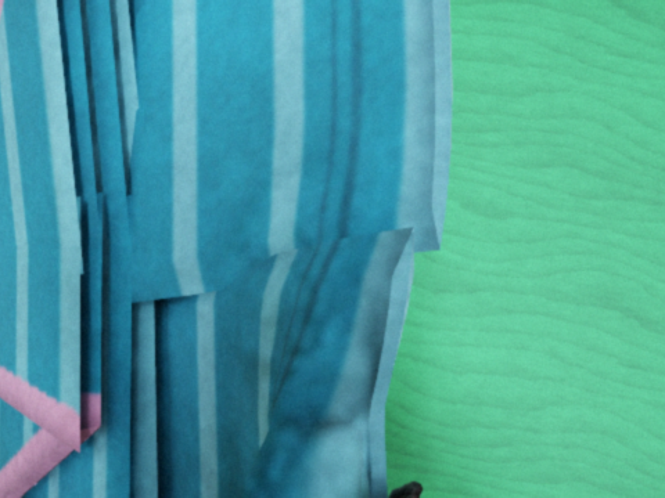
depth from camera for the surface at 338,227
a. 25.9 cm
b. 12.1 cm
b
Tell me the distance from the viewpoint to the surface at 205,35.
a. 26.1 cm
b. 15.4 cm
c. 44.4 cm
b
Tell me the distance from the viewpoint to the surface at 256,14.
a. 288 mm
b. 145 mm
b
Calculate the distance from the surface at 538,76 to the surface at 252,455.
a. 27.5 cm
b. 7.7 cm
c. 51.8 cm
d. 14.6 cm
d
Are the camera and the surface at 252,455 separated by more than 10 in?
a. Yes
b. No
b
